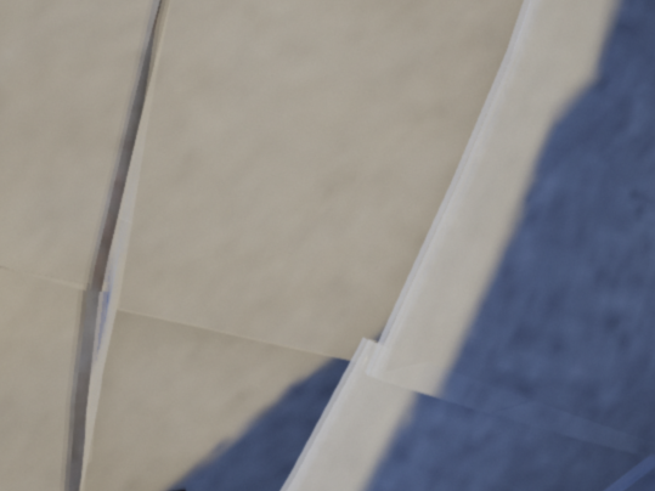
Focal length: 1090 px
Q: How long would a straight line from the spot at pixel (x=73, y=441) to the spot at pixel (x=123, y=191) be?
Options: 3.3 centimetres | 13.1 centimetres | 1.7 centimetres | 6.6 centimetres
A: 3.3 centimetres
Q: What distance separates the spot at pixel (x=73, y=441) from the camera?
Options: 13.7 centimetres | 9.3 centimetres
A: 13.7 centimetres
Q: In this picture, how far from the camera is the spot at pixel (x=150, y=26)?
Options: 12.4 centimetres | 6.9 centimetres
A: 12.4 centimetres
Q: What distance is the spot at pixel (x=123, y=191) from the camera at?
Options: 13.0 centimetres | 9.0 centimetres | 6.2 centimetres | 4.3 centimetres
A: 13.0 centimetres
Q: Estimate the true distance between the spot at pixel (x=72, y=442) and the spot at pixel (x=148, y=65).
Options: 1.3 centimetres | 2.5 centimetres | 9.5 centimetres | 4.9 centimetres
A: 4.9 centimetres
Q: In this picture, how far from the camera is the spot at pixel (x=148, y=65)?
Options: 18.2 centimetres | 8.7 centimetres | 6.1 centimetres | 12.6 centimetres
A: 12.6 centimetres
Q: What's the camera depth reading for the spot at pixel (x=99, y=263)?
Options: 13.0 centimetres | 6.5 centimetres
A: 13.0 centimetres
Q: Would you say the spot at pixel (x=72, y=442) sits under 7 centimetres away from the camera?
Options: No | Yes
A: No
